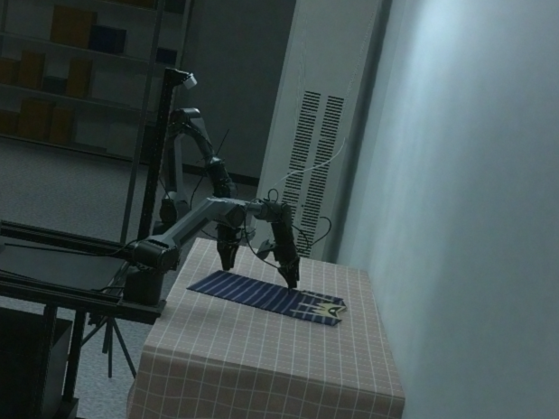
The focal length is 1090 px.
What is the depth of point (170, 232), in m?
2.77
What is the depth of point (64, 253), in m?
3.21
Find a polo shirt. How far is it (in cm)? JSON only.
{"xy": [309, 310], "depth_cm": 302.4}
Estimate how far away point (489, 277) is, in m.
1.86
